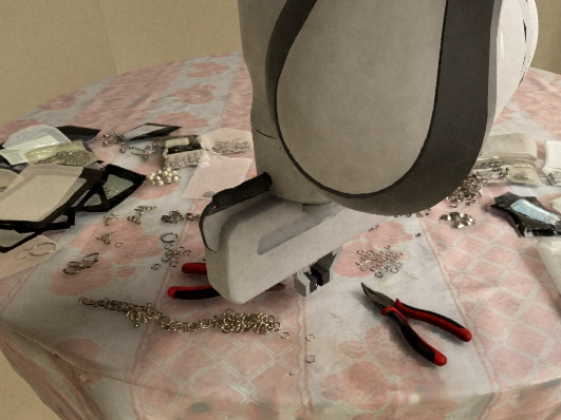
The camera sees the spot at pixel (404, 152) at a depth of 15.7cm.
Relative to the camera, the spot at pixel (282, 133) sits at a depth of 18.6cm.
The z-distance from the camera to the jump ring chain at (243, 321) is 40.0cm.
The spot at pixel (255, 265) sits 32.1cm from the camera.
